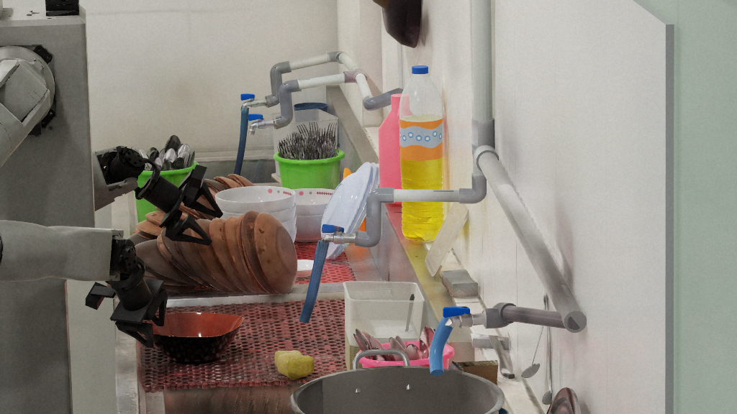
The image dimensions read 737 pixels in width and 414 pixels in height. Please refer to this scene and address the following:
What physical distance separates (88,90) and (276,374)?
0.627 m

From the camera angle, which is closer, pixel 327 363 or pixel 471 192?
pixel 471 192

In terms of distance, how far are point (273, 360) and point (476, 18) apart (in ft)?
2.907

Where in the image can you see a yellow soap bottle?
(427, 161)

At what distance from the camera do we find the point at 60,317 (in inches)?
197.17

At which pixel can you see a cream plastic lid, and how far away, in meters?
[440, 254], 4.927 meters

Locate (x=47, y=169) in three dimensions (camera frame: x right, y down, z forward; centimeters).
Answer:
(-59.3, -7.0, 494.5)

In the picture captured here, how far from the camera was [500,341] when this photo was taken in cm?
442.3

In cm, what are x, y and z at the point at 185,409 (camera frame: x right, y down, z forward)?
(-33.3, 36.8, 487.1)

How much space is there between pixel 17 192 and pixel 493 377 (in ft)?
3.765

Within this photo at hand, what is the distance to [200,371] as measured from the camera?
4.933 meters

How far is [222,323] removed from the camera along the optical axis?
5.073m

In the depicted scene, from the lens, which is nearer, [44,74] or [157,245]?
[44,74]

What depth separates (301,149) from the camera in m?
6.145

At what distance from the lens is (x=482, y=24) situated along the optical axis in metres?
4.444

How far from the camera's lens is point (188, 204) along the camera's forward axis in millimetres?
5319

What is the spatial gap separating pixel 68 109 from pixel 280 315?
2.184 feet

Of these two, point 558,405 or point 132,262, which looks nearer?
point 558,405

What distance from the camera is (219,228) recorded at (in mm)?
5430
